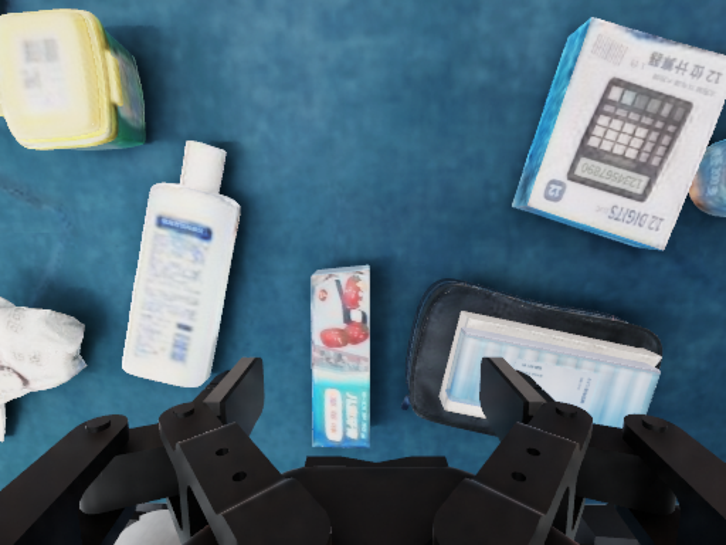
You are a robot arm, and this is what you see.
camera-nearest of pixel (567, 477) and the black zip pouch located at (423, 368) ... pixel (567, 477)
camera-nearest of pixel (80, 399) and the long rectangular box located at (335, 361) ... the long rectangular box located at (335, 361)
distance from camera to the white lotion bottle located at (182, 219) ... 29.1 cm
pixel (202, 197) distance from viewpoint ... 28.9 cm
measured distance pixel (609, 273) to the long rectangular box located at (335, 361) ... 26.1 cm
